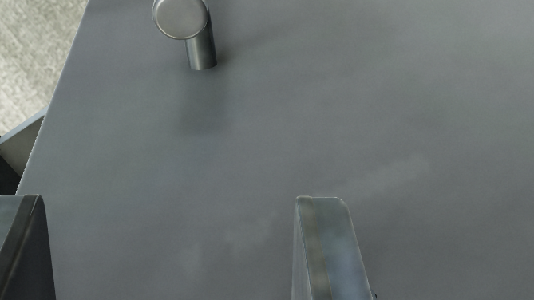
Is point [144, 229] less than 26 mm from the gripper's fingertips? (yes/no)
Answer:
no
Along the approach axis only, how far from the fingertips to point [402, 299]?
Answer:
Something like 1.0 in.
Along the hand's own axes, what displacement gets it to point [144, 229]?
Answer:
The hand-frame displacement from the fingertips to point [144, 229] is 0.3 in to the left, 0.9 in down and 2.2 in forward.
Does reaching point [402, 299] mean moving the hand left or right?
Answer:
Right for point [402, 299].
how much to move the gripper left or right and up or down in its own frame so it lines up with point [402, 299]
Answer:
It's 1.4 in to the right and 0.8 in down.
